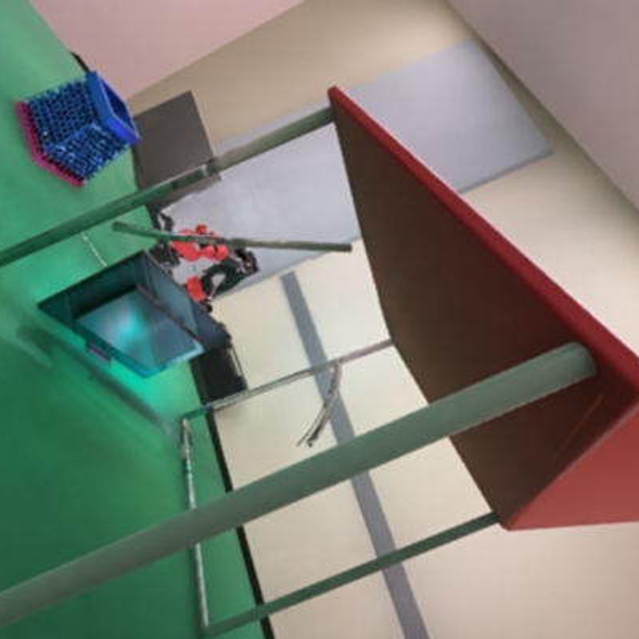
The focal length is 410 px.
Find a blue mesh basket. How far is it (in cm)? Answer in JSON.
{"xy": [69, 120], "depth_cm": 73.9}
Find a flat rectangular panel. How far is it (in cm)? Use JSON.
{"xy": [155, 320], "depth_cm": 62.5}
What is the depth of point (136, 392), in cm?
71.7
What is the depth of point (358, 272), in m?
2.166
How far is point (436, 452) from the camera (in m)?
1.823
